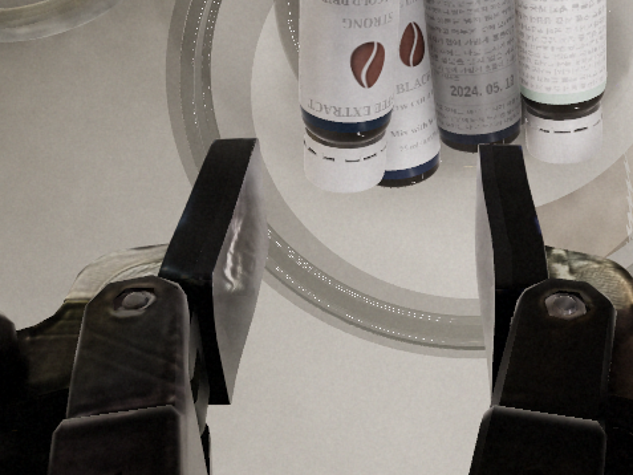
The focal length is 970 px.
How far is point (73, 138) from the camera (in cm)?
29.7
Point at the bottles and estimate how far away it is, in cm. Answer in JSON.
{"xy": [478, 104], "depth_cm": 25.7}
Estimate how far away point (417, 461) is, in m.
0.352
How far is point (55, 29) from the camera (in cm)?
23.8
